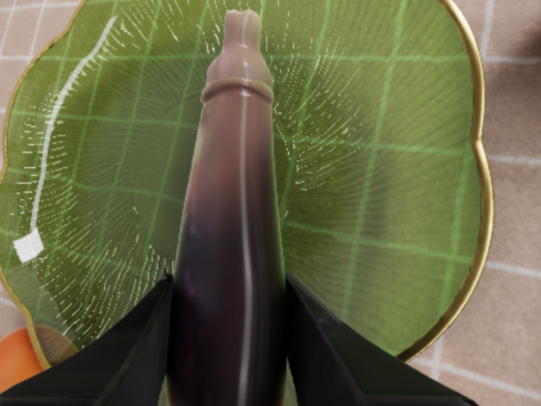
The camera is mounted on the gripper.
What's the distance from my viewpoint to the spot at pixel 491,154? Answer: Somewhere near 148 millimetres.
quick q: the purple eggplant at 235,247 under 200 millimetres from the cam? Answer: yep
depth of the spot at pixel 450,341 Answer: About 140 millimetres.
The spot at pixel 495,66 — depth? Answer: Somewhere near 153 millimetres.
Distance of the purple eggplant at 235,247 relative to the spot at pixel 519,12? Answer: 175 millimetres
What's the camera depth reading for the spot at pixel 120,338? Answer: It's roughly 68 millimetres from the lens.
